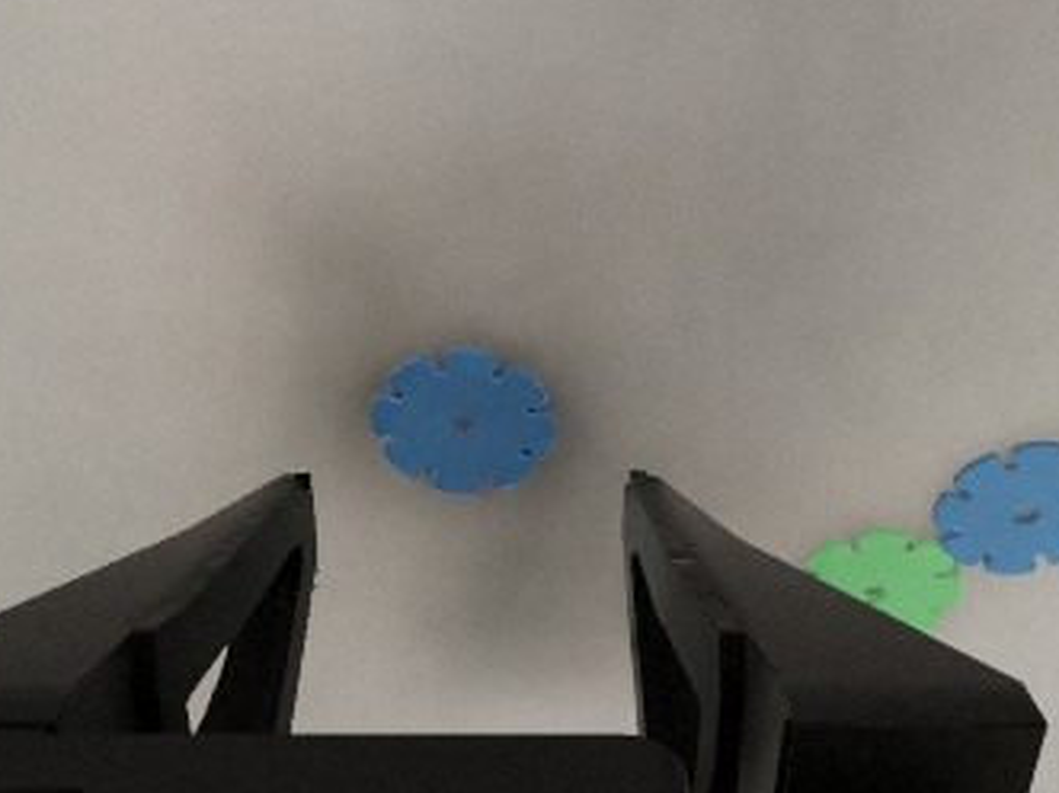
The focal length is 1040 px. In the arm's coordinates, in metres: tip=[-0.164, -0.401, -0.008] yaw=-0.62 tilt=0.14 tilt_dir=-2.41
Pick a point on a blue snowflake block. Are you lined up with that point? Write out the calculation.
Blue snowflake block: at (427, 433)
Where the gripper would land: (480, 404)
Error right in the picture: about -0.010 m
Error up in the picture: about -0.007 m
Picture right, in the arm's axes = (cos(yaw), sin(yaw)) = (cos(-0.62), sin(-0.62)) = (0.814, -0.581)
Picture up, in the arm's axes = (-sin(yaw), cos(yaw)) = (0.581, 0.814)
Move = error right * picture right + error up * picture up = -0.010 * (0.814, -0.581) + (-0.007) * (0.581, 0.814) = (-0.012, 0.000) m
Goal = tip + move = (-0.164, -0.401) + (-0.012, 0.000) = (-0.176, -0.401) m
Distance to move = sqrt((-0.012)^2 + 0.000^2) = 0.012 m
Lined up (within 0.02 m)? 0.012 < 0.02, so yes
